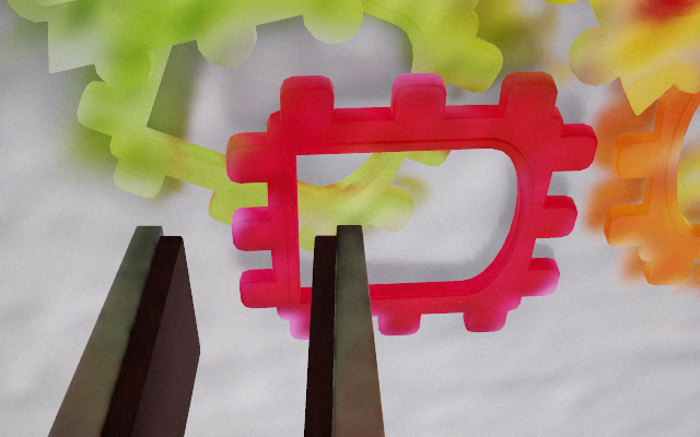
From the tips of the fingers, how far forward along the approach axis is the surface at (524, 200) in millimeters?

14 mm

Is the surface at (521, 90) or the surface at (330, 214) nearer my end effector?

the surface at (330, 214)

what sideways move puts the gripper in line with the surface at (524, 200) in millimeters?

right: 41 mm

